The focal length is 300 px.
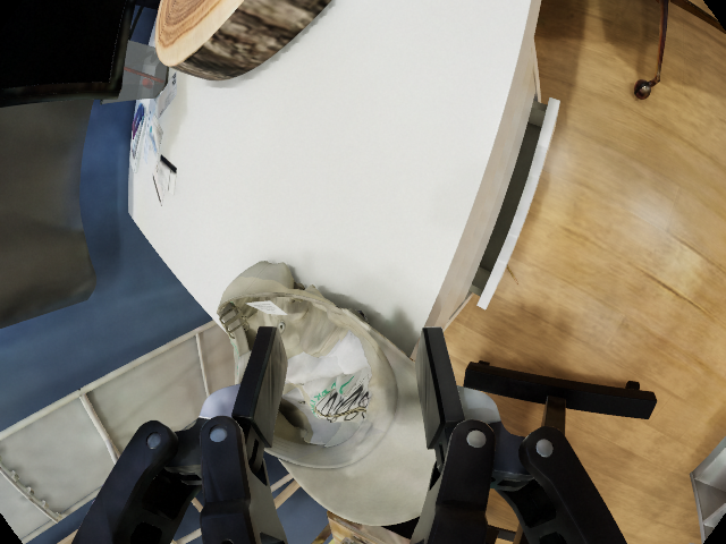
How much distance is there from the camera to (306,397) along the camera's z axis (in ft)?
0.79

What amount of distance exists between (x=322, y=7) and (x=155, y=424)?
273 millimetres

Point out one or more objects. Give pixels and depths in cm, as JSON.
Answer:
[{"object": "white card", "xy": [168, 176], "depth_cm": 37.9}, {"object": "brown chair", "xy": [642, 93], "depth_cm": 44.0}]

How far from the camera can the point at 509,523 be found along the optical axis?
0.97m

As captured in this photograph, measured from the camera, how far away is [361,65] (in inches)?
6.81

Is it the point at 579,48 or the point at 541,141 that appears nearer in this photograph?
the point at 541,141

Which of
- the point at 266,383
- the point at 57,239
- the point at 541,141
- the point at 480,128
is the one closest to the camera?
the point at 266,383

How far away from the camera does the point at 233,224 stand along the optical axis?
0.961 ft

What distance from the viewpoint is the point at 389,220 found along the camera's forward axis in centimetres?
19.0

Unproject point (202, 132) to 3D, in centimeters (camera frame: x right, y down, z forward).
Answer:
(-19.5, -17.0, 30.2)

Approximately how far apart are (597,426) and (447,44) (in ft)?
3.86

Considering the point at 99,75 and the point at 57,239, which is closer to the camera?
the point at 99,75

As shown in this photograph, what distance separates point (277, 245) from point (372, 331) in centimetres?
12.9

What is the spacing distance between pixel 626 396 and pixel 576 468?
902mm

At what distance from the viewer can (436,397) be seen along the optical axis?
0.08 m

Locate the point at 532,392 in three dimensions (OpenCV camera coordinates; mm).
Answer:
(488, 348, 721)

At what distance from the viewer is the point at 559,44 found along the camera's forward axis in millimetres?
564

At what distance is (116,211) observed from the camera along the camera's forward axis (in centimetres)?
56.2
